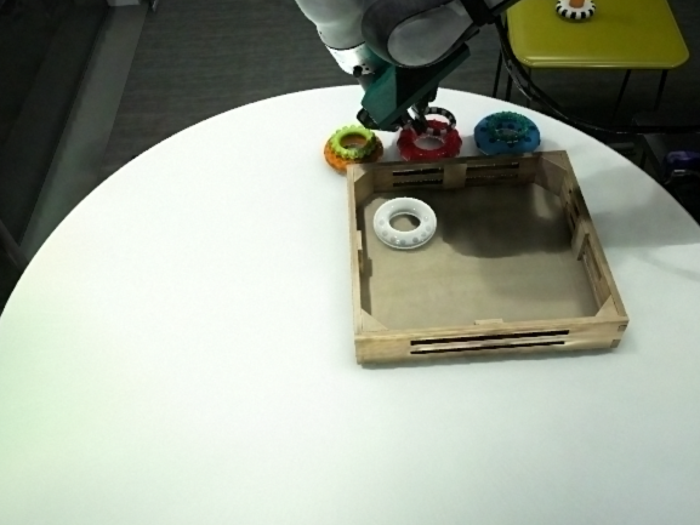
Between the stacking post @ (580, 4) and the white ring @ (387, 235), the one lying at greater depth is the stacking post.
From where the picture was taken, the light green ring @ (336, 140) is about 963 millimetres away.
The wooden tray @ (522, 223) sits 879 millimetres from the camera.
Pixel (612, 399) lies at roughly 714 millimetres from the camera.
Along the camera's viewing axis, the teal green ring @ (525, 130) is 950 millimetres out.
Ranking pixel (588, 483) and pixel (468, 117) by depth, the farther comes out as pixel (468, 117).
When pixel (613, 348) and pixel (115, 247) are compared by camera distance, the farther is pixel (115, 247).
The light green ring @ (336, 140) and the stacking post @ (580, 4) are 1155 millimetres apart.
